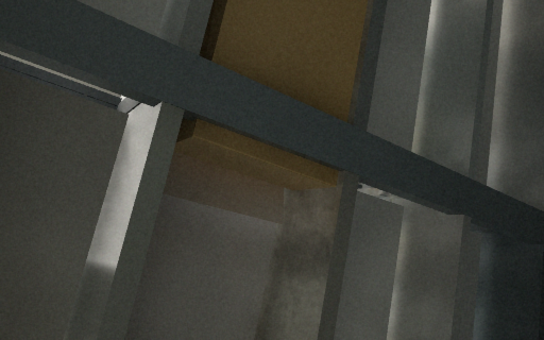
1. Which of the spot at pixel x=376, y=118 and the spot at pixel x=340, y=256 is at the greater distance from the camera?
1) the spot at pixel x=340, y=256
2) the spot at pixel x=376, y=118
2
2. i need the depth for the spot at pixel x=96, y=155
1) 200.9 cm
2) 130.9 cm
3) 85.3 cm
3
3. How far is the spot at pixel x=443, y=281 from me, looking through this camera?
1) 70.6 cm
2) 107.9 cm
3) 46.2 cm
2
